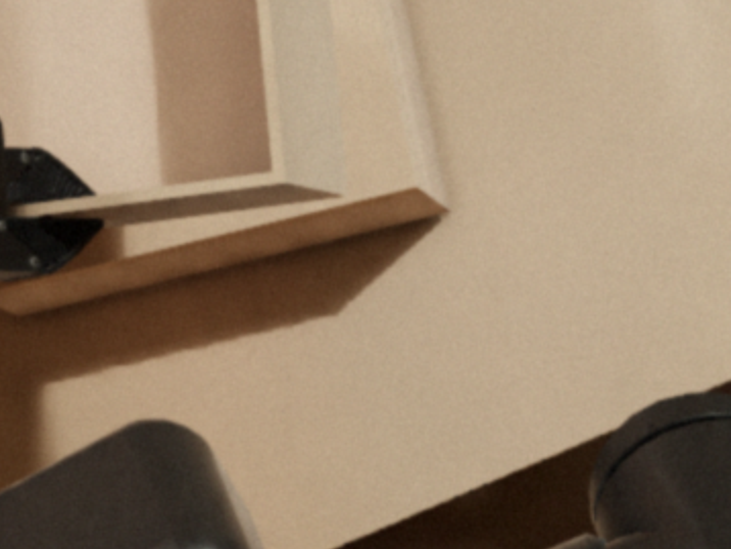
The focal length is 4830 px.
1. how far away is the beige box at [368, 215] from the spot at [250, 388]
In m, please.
0.12 metres.
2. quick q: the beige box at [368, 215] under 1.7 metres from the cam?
Nope.
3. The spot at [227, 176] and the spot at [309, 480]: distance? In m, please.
0.33 metres.
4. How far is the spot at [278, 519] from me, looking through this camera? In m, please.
2.48 metres.
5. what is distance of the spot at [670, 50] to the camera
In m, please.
2.47 metres.
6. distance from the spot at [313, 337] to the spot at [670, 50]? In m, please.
0.24 metres.
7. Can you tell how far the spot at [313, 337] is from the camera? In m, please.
2.48 metres.
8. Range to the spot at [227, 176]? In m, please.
2.18 metres.
